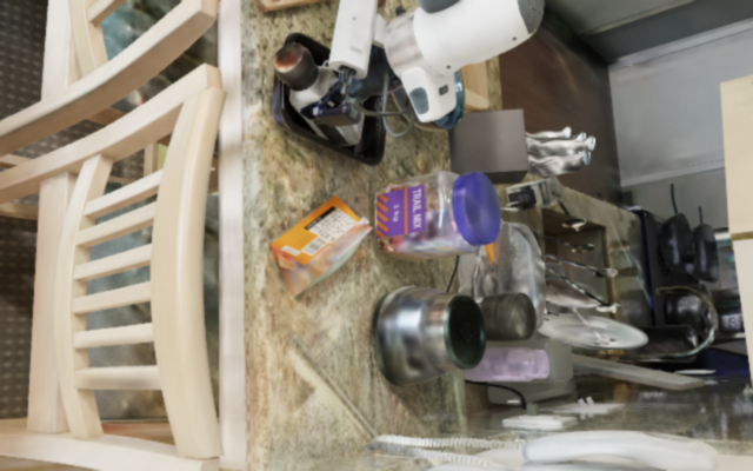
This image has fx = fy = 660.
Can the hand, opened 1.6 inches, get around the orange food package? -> No.
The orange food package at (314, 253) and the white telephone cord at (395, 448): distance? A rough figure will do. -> Roughly 11 inches.
